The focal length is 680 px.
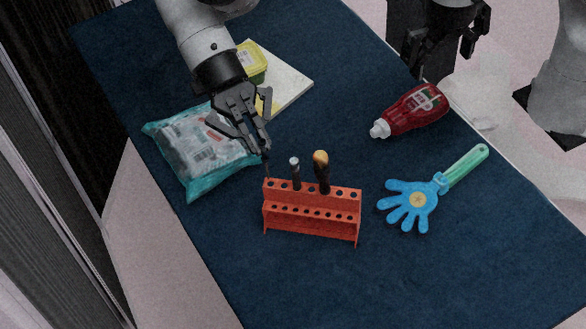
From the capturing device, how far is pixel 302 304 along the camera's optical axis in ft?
3.88

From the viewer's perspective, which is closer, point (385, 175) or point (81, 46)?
point (385, 175)

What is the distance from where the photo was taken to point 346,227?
1.24 m

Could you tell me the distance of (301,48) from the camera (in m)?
1.56

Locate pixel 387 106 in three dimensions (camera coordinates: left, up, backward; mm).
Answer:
(-201, 123, -1439)

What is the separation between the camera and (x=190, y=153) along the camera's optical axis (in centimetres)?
135.2

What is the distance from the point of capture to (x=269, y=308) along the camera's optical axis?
3.885 ft

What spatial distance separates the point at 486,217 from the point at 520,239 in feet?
0.24

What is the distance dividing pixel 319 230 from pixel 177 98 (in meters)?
0.47

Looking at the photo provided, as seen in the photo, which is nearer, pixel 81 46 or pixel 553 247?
pixel 553 247

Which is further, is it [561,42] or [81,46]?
[81,46]

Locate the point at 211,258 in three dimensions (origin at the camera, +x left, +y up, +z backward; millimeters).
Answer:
(150, -173, -1252)

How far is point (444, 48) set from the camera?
1.80m

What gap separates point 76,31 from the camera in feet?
5.43

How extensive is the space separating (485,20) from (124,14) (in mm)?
976

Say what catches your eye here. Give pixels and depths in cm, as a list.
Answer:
- orange holder (310, 218): 125.5 cm
- black thin screwdriver (264, 154): 113.4 cm
- red ketchup bottle (400, 116): 136.5 cm

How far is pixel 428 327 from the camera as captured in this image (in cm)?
114.2

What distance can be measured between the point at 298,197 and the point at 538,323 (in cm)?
45.7
